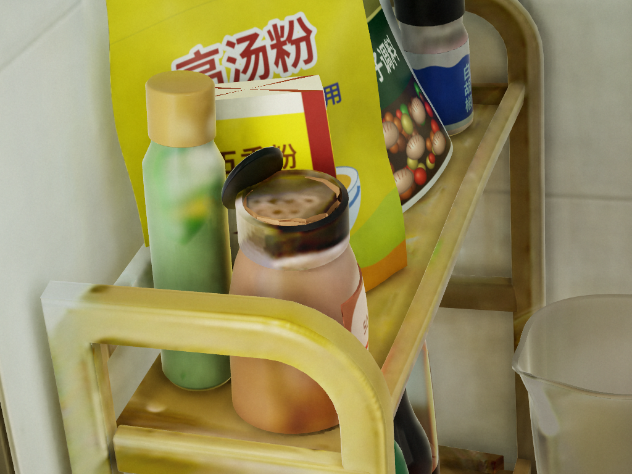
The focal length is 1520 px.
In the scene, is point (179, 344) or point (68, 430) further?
point (68, 430)

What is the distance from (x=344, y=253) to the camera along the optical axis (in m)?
0.647

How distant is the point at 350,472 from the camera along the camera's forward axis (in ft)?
2.068

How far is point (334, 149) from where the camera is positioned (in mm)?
743

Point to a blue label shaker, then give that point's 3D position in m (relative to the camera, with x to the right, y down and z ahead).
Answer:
(439,78), at (0.073, -0.094, 0.903)

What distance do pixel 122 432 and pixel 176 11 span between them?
0.624ft

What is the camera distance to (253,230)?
2.062 ft

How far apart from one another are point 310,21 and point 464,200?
0.143 meters

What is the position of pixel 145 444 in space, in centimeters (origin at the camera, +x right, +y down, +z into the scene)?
(-7.4, 9.0, 65.7)

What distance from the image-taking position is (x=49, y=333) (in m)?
0.643

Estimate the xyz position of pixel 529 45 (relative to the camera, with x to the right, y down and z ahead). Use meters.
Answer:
(0.131, -0.117, 0.935)

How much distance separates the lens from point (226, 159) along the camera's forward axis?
2.240 feet

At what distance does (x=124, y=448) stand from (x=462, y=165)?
31.4 centimetres

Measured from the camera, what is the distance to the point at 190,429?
2.211 feet

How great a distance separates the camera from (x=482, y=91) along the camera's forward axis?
0.962m

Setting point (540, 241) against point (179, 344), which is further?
point (540, 241)

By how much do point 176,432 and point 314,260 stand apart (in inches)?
3.97

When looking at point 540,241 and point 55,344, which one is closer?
point 55,344
